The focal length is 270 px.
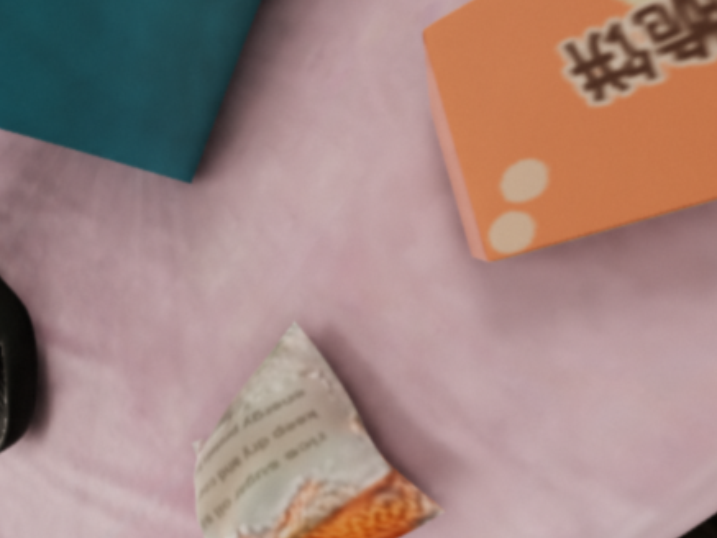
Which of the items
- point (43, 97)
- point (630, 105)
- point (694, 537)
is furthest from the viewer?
point (694, 537)

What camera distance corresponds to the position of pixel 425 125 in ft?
0.379

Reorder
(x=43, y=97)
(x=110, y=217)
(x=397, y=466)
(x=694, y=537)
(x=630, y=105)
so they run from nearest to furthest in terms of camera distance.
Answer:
1. (x=630, y=105)
2. (x=43, y=97)
3. (x=397, y=466)
4. (x=110, y=217)
5. (x=694, y=537)

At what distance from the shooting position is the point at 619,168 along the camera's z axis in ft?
0.193

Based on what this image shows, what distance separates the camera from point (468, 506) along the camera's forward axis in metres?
0.124

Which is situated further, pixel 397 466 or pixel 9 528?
pixel 9 528

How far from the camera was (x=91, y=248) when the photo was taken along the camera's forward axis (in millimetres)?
190

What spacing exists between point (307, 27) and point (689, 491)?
25.1cm

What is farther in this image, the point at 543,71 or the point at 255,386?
the point at 255,386

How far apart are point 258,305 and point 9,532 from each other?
31.5cm

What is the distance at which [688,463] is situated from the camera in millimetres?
100

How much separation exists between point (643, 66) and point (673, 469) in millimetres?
138

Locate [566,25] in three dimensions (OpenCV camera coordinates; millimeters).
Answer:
(50, -58, 59)

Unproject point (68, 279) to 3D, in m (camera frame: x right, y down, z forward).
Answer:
(-0.207, 0.006, 0.200)

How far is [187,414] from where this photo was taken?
172 mm

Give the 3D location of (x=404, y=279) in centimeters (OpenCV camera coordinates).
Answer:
(2.2, 0.4, 12.4)

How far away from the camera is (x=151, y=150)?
132mm

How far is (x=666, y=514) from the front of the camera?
0.104 metres

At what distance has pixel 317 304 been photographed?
0.456 ft

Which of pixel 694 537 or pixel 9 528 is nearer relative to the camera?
pixel 9 528

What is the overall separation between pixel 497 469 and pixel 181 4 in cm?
24.1

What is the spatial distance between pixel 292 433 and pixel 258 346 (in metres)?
0.053

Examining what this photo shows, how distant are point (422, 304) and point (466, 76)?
8.6 cm
